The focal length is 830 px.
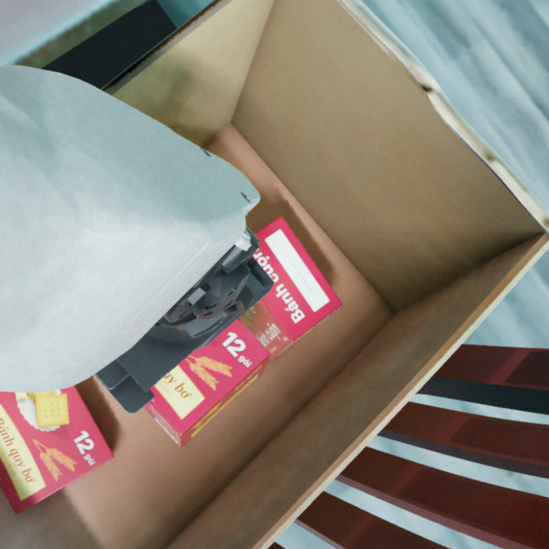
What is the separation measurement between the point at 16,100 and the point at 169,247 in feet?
0.224

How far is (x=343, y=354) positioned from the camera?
0.850 meters

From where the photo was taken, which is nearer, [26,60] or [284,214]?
[26,60]

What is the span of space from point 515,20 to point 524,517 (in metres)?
1.344

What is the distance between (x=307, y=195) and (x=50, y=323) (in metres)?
0.591

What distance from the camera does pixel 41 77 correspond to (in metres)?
0.297

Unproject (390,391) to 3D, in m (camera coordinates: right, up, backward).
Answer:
(0.077, -0.078, -0.551)

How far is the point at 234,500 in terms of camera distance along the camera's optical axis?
2.256 feet

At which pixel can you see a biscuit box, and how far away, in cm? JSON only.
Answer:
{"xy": [30, 443], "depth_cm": 70.8}

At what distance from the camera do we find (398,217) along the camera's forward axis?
72.1cm

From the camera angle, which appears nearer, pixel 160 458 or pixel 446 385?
pixel 446 385

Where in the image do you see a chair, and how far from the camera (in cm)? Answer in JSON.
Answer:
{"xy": [492, 520], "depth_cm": 46.0}

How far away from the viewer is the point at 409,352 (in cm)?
61.3

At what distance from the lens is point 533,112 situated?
1.549 meters

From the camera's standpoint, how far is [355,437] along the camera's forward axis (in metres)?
0.522

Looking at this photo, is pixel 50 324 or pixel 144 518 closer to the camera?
pixel 50 324

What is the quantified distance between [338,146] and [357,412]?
0.248 meters

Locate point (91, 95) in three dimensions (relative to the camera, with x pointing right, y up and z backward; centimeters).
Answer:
(-7.0, 6.9, -32.1)

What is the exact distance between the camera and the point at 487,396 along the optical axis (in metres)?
0.618
